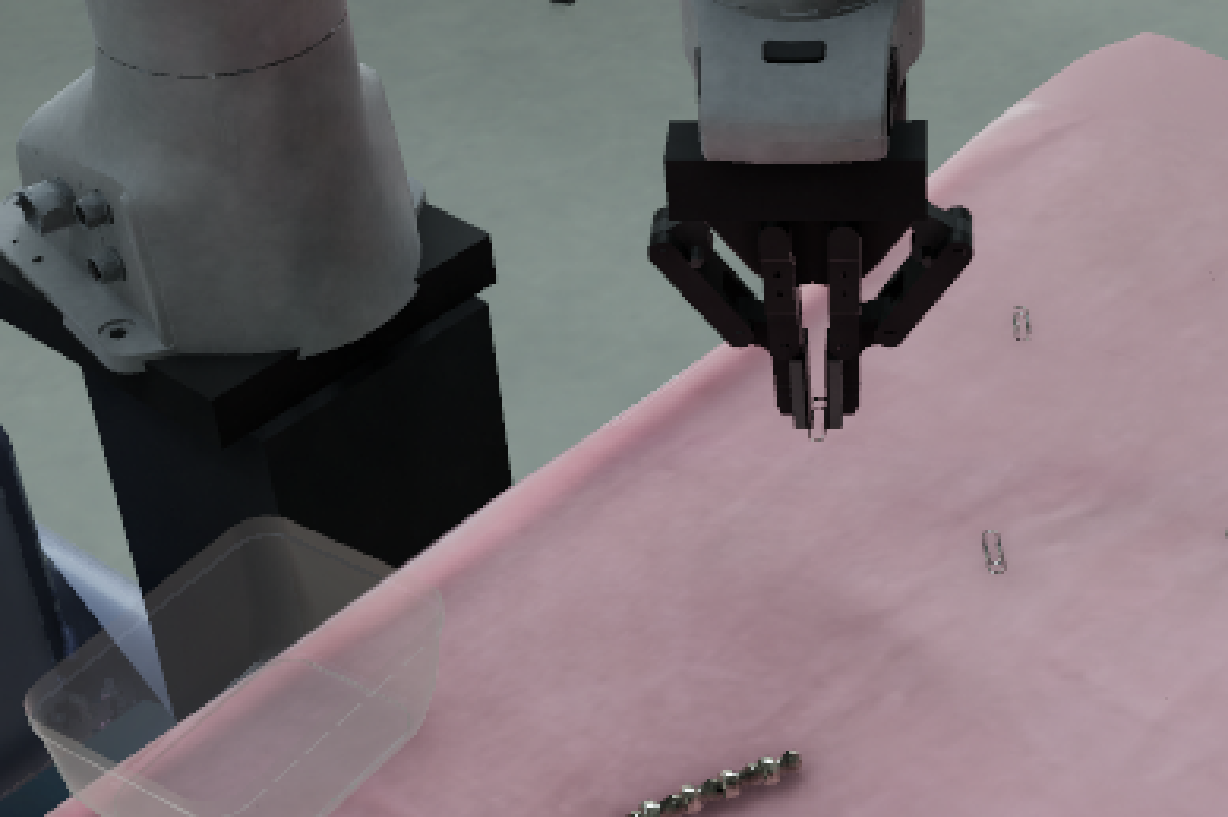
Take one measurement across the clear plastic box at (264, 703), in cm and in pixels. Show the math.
Physical size ≈ 11.1 cm
Edge pixels: (158, 586), (347, 794)
Size in pixels = √((347 - 158)² + (794 - 586)²) = 281 px
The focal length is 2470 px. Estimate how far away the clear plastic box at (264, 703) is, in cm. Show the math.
Distance = focal length · physical size / size in pixels = 2470 · 11.1 / 281 = 97.6 cm
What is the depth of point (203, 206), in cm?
108.0
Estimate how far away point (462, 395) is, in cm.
121.0
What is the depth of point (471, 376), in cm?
121.0
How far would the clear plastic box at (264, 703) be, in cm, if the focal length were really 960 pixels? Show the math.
Distance = focal length · physical size / size in pixels = 960 · 11.1 / 281 = 37.9 cm
